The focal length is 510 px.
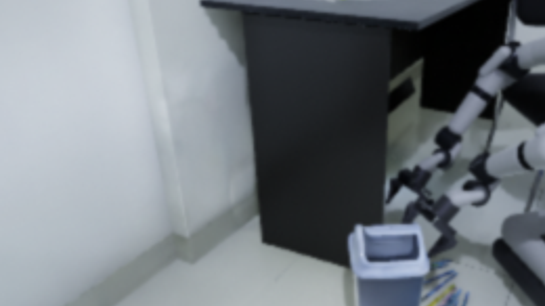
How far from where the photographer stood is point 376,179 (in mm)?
1287

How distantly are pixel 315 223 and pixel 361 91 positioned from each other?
1.425ft

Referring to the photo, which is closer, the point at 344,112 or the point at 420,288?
the point at 420,288

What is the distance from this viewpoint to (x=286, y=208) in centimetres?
150.2

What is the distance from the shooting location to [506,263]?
1.289 metres

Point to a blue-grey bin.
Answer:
(386, 252)

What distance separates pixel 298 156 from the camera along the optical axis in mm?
1402

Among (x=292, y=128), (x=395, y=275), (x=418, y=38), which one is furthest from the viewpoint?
(x=418, y=38)

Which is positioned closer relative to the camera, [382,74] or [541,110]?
[382,74]

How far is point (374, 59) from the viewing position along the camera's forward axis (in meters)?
1.169

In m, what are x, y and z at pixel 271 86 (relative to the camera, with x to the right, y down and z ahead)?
(0.000, -0.172, 1.365)

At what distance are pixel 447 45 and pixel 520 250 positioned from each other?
4.779ft

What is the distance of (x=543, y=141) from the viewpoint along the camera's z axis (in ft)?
2.982

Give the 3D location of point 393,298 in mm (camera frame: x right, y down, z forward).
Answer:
(269, 329, 1121)

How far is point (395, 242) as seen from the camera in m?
1.167

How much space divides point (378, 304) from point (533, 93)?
2.606 ft

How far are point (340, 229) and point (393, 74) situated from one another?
2.838ft

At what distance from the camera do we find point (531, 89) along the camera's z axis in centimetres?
143.7
